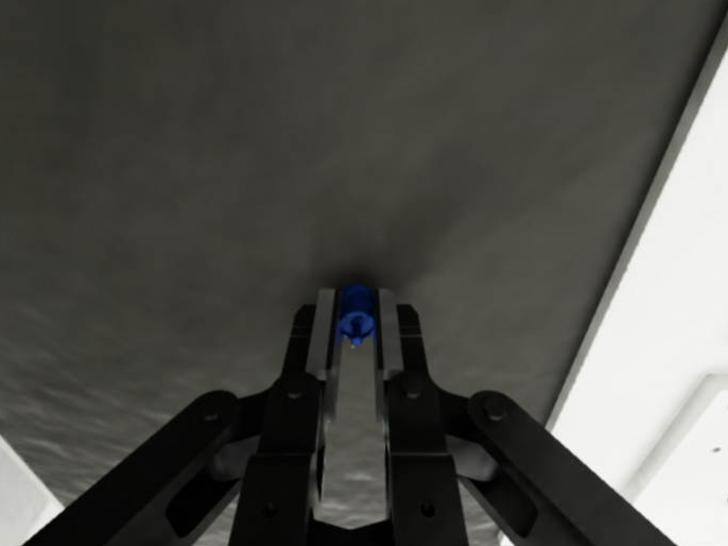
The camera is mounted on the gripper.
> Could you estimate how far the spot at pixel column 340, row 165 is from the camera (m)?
Approximately 0.12 m.
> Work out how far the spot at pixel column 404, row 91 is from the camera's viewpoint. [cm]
The camera is 11 cm from the spot at pixel column 404, row 91.
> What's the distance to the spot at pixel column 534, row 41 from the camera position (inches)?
4 in from the camera.
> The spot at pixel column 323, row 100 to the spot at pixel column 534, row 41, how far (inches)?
Straight line: 2 in.
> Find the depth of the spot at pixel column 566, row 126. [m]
Roughly 0.12 m from the viewpoint.
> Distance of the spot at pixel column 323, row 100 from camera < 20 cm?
Yes
